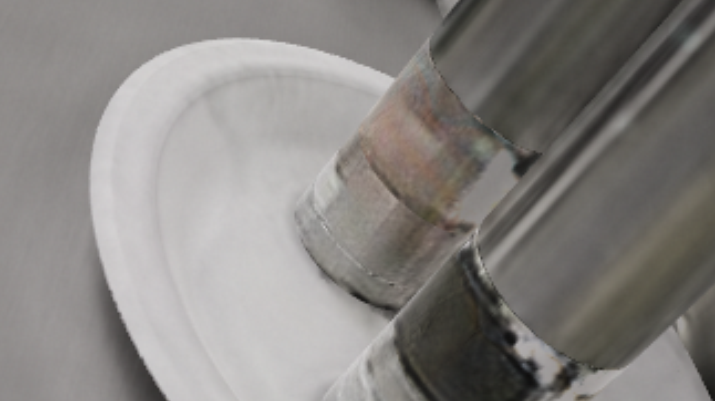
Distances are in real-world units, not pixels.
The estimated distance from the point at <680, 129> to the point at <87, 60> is 8.0 in.
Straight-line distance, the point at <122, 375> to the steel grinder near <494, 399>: 3.5 in.
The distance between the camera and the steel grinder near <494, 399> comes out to 12.7 in.
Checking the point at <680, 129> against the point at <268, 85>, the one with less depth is the point at <680, 129>.
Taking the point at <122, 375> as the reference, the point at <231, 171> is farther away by 3.1 in.
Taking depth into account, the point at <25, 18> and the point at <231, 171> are 2.9 in apart.
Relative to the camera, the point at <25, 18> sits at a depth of 16.5 in.
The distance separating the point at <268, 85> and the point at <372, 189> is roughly 2.4 in.
